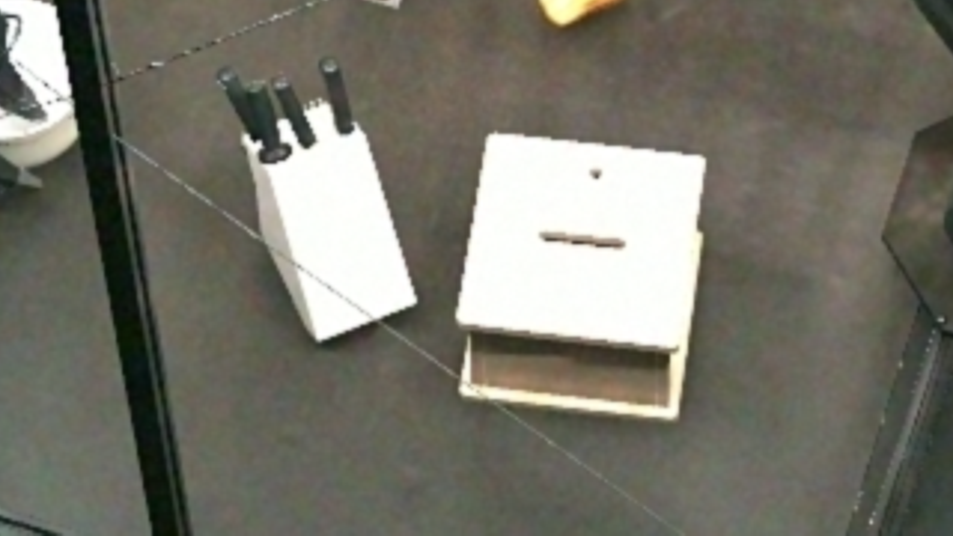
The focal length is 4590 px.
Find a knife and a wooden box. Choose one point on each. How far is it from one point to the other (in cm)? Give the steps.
Knife: at (293, 111), depth ≈ 307.2 cm
Wooden box: at (588, 275), depth ≈ 306.1 cm
Difference in the image plane ≈ 22.5 cm
Depth difference = 307.2 − 306.1 = 1.1 cm
Straight-line distance = √(difference in the image plane² + depth difference²) = √(22.5² + 1.1²) = 22.5 cm
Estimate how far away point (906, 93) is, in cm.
326.6
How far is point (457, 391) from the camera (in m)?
3.140
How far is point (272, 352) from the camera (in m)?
3.155
